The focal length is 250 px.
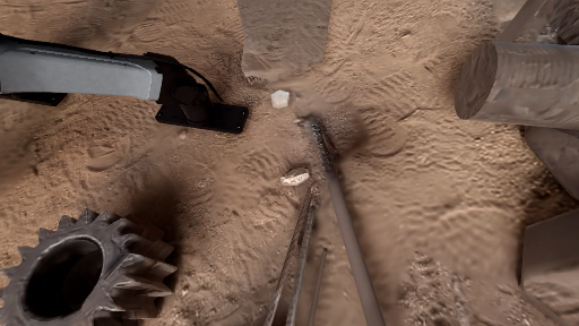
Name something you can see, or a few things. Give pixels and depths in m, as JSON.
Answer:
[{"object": "grey-brown cylinder", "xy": [532, 91], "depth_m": 0.313}, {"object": "grey-brown gear", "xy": [115, 246], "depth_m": 0.310}, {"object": "small stone", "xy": [296, 174], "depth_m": 0.448}, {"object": "long thin metal rod", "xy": [362, 272], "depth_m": 0.324}]

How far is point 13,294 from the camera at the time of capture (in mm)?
286

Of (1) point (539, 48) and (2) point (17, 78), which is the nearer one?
(2) point (17, 78)

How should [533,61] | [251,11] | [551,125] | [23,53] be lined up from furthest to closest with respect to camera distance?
[251,11], [551,125], [533,61], [23,53]

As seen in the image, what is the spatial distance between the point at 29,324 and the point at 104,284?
0.079m

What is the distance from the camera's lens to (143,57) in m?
0.387

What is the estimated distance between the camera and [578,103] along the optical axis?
1.015ft

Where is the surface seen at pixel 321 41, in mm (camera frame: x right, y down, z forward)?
(81, -306, 620)

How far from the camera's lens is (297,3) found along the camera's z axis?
667mm

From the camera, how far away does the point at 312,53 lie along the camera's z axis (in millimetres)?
606

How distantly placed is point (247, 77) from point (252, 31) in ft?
0.534

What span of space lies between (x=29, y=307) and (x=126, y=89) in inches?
11.76

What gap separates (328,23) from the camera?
0.642m

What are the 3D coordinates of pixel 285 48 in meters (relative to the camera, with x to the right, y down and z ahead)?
(-0.010, -0.283, 0.609)

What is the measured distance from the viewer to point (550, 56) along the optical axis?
0.309m

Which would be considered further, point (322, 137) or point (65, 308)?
point (322, 137)

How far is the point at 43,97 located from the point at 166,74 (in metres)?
0.426

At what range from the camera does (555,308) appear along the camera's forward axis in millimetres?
291
